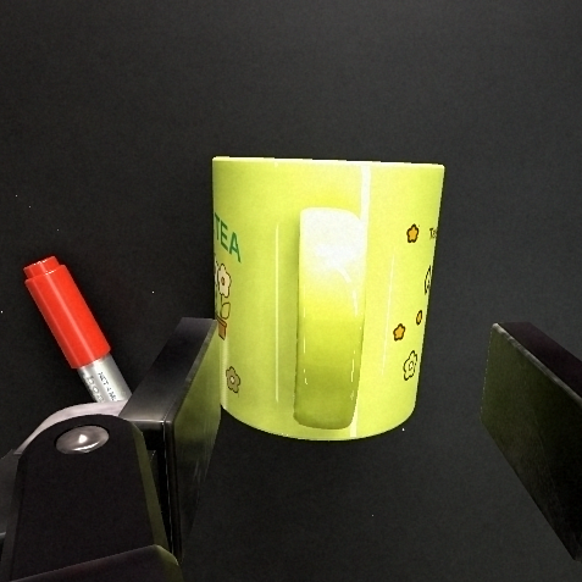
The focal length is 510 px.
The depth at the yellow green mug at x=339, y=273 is 13.0 cm.
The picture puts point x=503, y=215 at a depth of 25.5 cm.
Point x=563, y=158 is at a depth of 25.3 cm.
